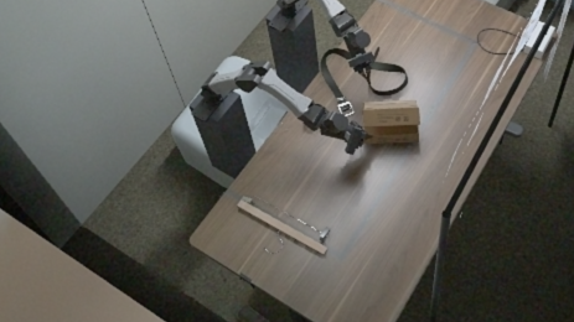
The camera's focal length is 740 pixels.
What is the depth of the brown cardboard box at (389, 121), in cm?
258.4
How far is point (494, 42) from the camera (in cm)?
295.3
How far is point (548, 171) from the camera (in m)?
3.556
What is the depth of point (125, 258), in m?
3.338
